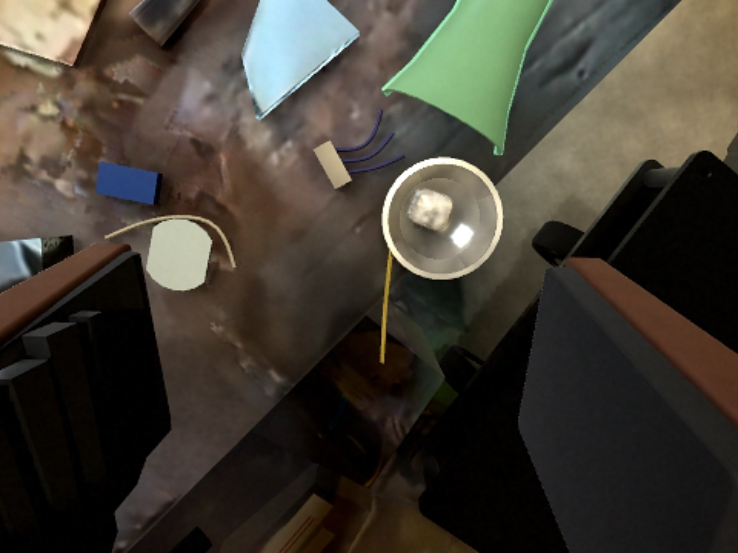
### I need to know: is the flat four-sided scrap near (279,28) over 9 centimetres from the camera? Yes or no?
Yes.

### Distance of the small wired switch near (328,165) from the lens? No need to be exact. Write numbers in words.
Fifteen centimetres.

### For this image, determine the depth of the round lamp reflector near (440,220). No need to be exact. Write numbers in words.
Fifteen centimetres.

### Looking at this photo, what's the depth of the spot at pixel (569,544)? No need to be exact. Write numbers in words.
Five centimetres.

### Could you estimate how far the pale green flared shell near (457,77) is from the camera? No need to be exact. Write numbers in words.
Fourteen centimetres.

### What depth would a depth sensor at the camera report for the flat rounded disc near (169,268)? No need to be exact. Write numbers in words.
Sixteen centimetres.

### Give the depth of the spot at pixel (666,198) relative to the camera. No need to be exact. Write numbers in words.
Forty-seven centimetres.

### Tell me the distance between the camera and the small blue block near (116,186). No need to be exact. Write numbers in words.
Sixteen centimetres.

